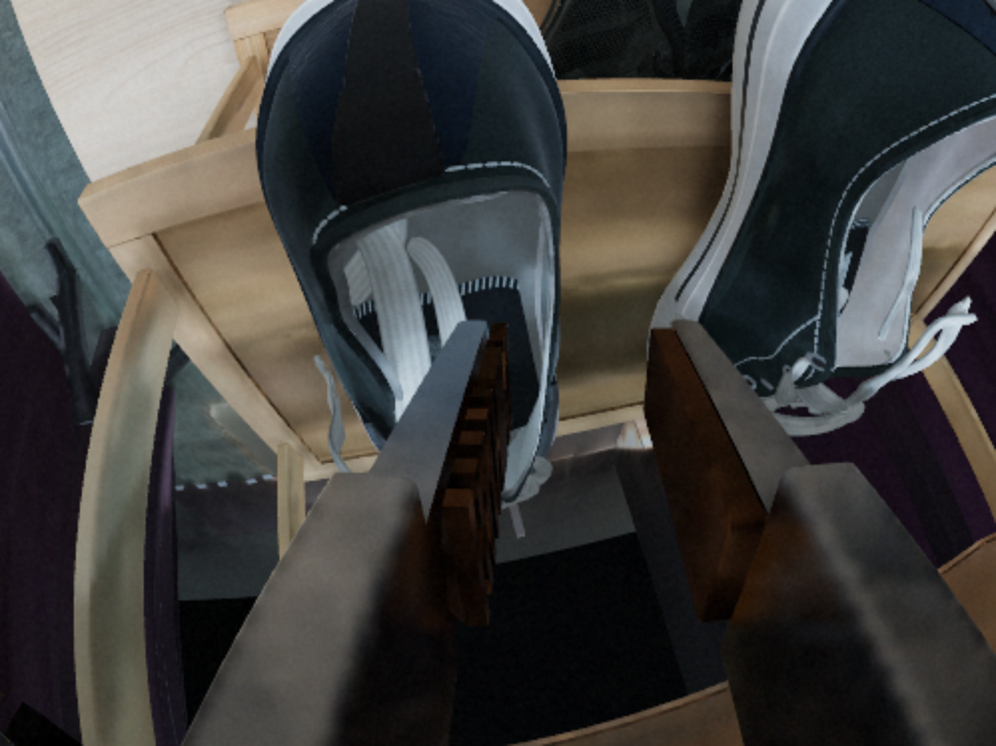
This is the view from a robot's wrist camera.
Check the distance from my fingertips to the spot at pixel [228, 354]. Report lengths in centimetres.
17.3 cm
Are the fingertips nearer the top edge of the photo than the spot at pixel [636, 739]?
Yes
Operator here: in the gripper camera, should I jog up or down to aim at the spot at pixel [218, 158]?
Up
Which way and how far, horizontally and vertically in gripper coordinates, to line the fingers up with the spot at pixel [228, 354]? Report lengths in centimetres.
13.7 cm left and 4.2 cm down
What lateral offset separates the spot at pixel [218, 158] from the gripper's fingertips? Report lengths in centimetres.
9.8 cm left
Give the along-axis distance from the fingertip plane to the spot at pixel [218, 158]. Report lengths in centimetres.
6.2 cm
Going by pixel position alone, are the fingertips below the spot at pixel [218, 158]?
Yes
